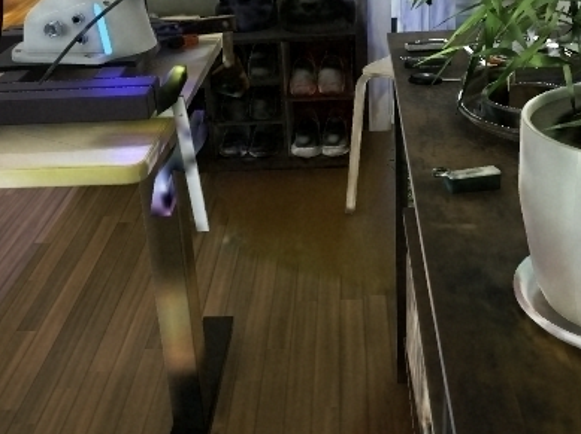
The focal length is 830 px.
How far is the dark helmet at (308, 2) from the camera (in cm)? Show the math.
Actual span ~ 24.1 cm
Endpoints: (280, 2), (355, 2)
Apparent span = 355 - 280 = 75 px
Distance = focal length * actual span / apparent span = 830 * 24.1 / 75 = 266.7 cm
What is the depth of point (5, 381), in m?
1.857
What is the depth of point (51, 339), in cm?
199.5
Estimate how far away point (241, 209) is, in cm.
257.4
